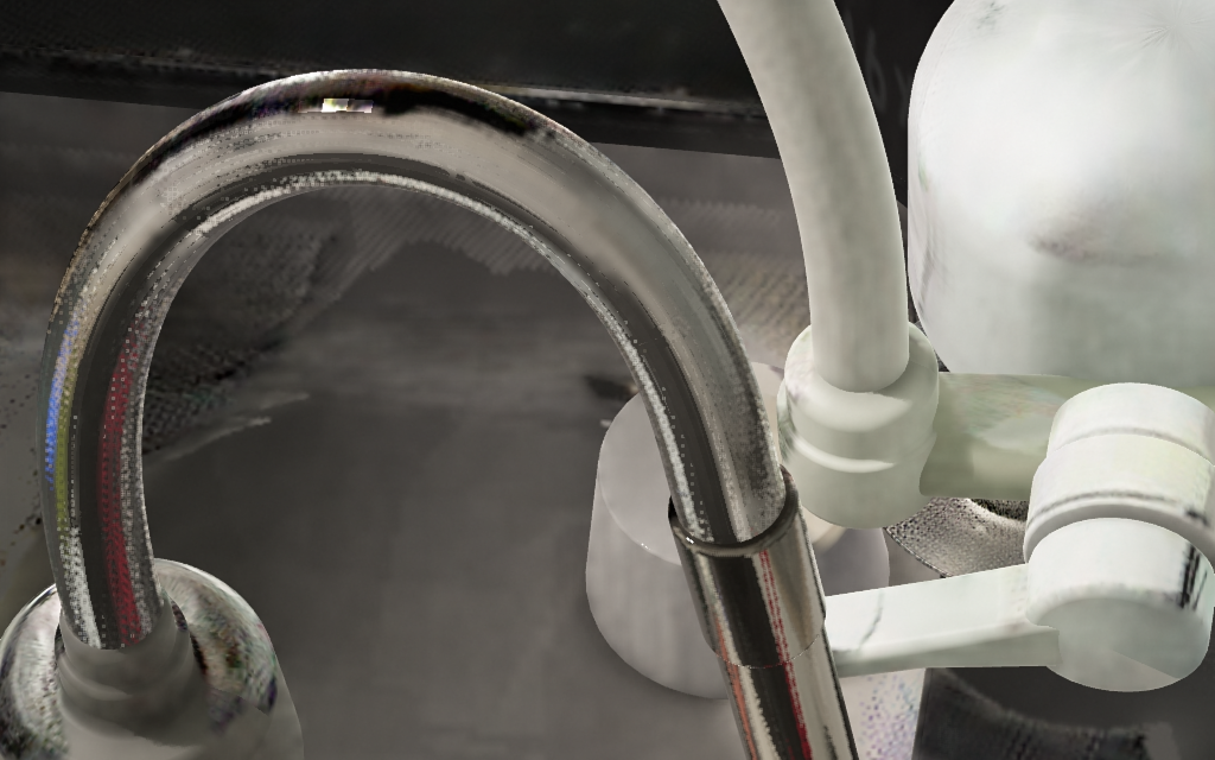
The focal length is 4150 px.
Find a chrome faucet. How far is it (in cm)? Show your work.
Pixel: (770, 570)
Endpoints: (705, 639), (826, 608)
Apparent span = sqrt((826 - 705)^2 + (639 - 608)^2) = 125 px
True span ≈ 1.8 cm
Distance from the camera = focal length * true span / apparent span = 4150 * 1.8 / 125 = 59.8 cm
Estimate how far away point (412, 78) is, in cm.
55.7
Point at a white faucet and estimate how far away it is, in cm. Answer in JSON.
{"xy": [1128, 589], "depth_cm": 78.0}
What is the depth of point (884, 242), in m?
0.781
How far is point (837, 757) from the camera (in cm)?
63.1
